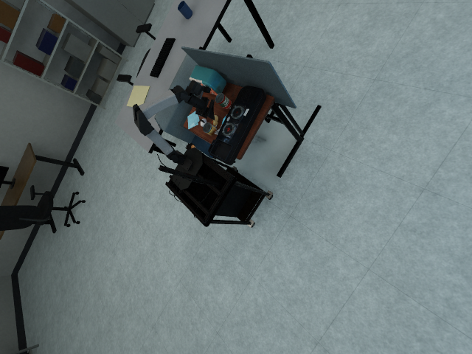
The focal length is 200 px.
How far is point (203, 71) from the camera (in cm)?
127.6
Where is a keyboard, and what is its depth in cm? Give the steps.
Location: (162, 58)
Endpoints: (153, 76), (171, 38)
Span in the image = sqrt((171 - 153)^2 + (76 - 38)^2) = 42 px
Real span ≈ 35.4 cm
Depth = focal length * real span / span in the image = 200 * 35.4 / 42 = 168.6 cm
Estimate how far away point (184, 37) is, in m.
1.690
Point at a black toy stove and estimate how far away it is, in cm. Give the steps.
Location: (245, 102)
Endpoints: (219, 159), (256, 87)
Span in the image = sqrt((256 - 219)^2 + (159 - 87)^2) = 81 px
Real span ≈ 46.7 cm
Depth = focal length * real span / span in the image = 200 * 46.7 / 81 = 115.3 cm
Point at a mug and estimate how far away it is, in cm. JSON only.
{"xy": [186, 15], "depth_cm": 167.3}
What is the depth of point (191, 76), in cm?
133.3
